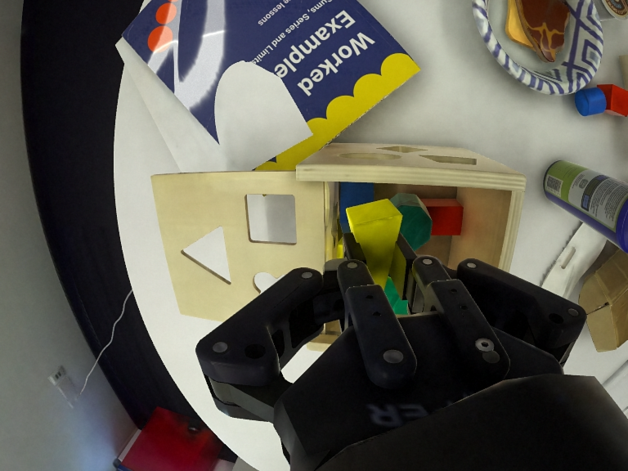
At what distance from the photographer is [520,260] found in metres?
0.309

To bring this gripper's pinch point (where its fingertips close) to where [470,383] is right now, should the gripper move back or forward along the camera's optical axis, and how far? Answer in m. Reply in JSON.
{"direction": "back", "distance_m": 0.104}

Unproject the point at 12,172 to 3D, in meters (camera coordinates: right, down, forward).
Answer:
(-1.679, -0.353, 1.131)

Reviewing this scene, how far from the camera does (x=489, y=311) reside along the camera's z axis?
117mm

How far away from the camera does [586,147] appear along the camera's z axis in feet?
0.801

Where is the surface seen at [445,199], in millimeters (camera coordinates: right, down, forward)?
(130, -36, 288)

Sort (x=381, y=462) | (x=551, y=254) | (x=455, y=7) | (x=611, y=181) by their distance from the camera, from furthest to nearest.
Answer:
(x=551, y=254)
(x=455, y=7)
(x=611, y=181)
(x=381, y=462)

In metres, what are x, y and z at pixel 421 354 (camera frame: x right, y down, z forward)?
(0.029, 0.033, 0.078)

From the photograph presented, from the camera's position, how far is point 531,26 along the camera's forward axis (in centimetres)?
20.0

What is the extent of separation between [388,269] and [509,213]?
8.5 cm

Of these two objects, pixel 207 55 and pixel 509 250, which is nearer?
pixel 509 250

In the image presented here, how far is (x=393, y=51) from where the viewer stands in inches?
8.85

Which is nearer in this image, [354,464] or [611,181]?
[354,464]

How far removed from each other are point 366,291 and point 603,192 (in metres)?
0.232

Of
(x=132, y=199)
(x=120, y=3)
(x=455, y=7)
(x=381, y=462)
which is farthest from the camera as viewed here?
(x=120, y=3)

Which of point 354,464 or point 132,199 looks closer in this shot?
point 354,464

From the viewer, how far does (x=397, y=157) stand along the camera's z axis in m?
0.210

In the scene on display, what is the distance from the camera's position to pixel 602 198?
6.71 inches

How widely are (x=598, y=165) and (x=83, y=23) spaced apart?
1910mm

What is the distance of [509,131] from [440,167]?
174 mm

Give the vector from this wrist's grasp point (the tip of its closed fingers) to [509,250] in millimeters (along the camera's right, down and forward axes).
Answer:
(92, 3, 0)

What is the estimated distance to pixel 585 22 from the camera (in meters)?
0.174

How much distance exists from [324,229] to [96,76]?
1.548 metres

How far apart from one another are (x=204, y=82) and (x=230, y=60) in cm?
3.2

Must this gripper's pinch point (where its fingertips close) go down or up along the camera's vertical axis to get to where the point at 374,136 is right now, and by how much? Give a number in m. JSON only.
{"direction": "up", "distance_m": 0.104}

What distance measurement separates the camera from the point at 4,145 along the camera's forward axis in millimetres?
1047

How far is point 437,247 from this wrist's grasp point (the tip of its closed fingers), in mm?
173
